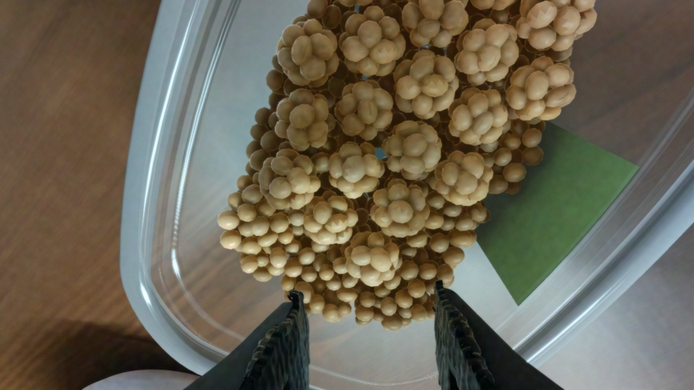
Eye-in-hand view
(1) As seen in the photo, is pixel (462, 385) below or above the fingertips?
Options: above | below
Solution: below
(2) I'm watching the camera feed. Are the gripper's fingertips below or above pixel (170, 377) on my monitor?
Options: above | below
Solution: above
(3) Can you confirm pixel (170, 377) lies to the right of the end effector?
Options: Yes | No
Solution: No
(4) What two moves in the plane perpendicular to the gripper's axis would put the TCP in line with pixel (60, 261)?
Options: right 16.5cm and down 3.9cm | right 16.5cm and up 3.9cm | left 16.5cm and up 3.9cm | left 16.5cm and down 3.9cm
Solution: left 16.5cm and down 3.9cm
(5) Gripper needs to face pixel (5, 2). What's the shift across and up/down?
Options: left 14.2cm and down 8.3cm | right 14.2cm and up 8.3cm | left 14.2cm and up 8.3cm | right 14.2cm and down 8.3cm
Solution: left 14.2cm and up 8.3cm
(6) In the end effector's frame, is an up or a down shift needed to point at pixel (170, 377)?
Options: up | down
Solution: down
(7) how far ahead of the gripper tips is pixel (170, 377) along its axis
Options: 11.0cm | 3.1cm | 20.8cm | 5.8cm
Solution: 5.8cm
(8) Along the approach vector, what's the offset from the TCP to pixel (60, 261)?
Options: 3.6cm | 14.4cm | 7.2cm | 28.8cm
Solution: 7.2cm
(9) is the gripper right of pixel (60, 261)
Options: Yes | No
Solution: Yes
